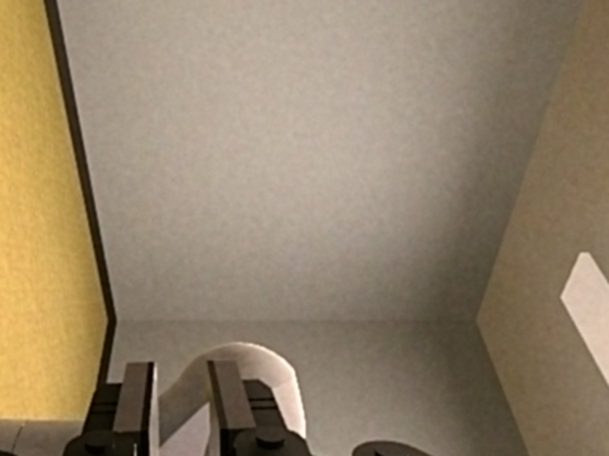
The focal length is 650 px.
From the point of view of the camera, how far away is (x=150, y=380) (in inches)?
5.29

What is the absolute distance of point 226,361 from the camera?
0.484 feet

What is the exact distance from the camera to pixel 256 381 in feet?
0.481

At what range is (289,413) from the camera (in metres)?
0.529

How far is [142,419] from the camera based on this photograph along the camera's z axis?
0.383 ft

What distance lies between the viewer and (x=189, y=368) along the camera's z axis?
1.774ft
